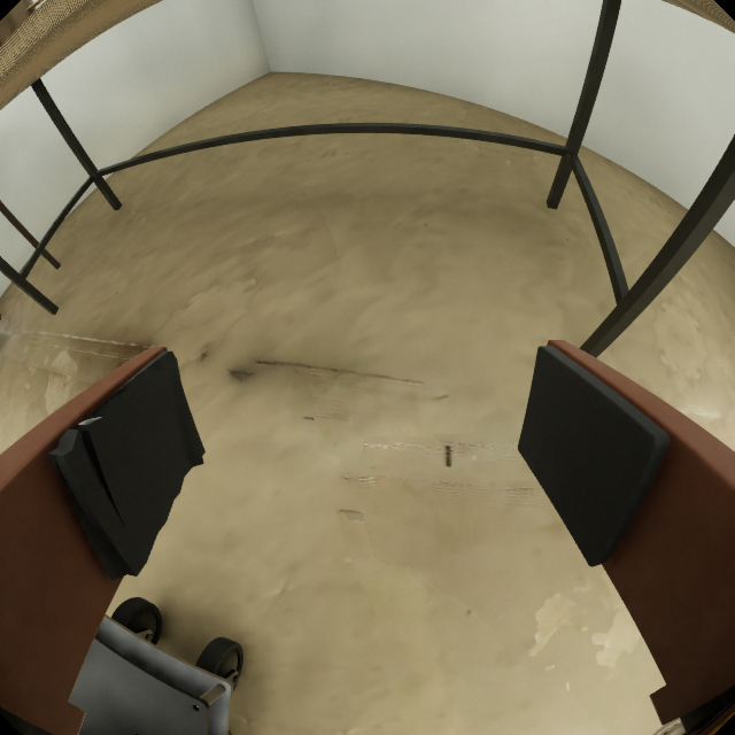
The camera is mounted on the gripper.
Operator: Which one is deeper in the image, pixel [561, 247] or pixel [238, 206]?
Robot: pixel [238, 206]
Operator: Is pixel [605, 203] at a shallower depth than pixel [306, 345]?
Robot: no
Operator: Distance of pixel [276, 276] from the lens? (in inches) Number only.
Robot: 42.6
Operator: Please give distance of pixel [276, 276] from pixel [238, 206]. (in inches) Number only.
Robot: 18.9
